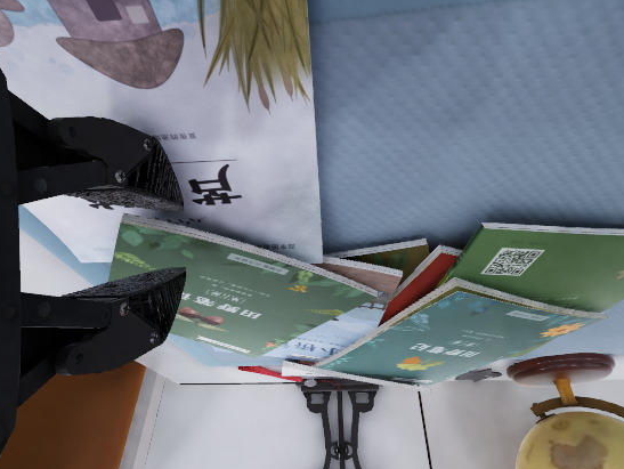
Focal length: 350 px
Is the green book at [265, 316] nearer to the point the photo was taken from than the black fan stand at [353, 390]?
yes
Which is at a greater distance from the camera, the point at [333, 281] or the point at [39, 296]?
point at [333, 281]
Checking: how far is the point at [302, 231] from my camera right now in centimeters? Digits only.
21.1
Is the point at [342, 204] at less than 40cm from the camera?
yes
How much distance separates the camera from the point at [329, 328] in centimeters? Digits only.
31.5
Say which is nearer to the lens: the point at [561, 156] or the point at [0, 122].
point at [0, 122]
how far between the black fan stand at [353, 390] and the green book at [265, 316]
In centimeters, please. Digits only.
39.4
